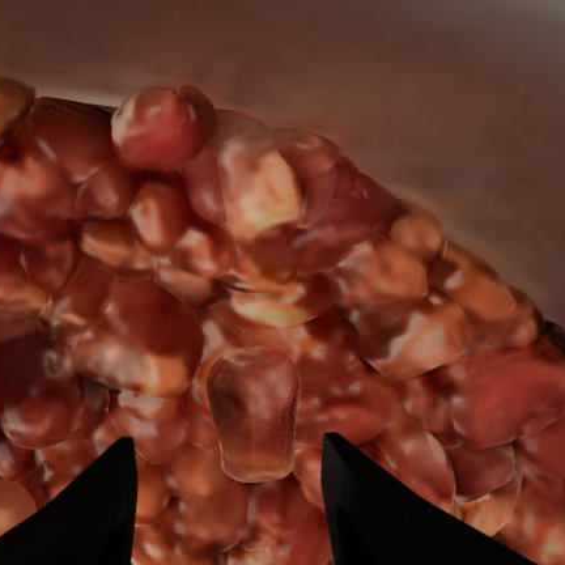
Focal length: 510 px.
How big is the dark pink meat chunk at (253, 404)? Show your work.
True span: about 3.5 cm
Endpoints: (253, 346), (253, 482)
Span in pixels = 482 - 346 = 136 px
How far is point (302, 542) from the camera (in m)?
0.145
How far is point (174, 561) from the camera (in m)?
0.142
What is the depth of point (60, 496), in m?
0.080
